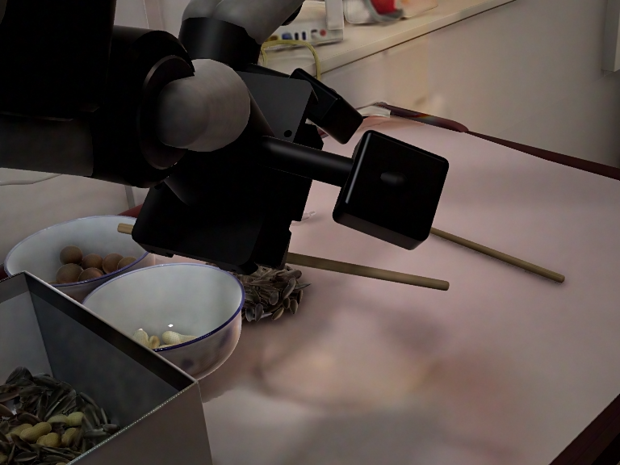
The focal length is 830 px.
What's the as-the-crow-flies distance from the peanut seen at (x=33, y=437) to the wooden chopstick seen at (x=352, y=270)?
about 28.4cm
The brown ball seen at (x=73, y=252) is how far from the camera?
about 81.0cm
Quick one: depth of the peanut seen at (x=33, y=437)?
about 60.7cm
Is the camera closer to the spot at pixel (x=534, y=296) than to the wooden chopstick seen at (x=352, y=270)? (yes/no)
no
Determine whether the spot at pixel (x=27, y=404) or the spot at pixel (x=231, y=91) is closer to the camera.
the spot at pixel (x=231, y=91)
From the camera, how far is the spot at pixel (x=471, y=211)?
about 93.0cm
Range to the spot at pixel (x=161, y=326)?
about 73.4cm
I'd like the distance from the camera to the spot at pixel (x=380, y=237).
about 37.5cm
